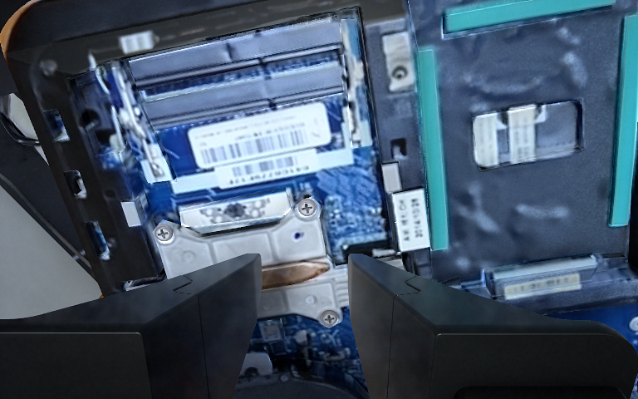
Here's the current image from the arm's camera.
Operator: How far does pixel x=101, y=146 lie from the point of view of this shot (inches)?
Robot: It's about 6.5 in away.
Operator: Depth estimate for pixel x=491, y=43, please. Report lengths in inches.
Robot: 6.1 in from the camera.
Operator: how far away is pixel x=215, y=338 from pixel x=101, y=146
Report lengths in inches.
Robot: 3.8 in
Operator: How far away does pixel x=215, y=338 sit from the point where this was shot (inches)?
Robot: 3.8 in from the camera.
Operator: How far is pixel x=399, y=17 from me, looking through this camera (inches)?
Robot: 5.6 in, roughly.
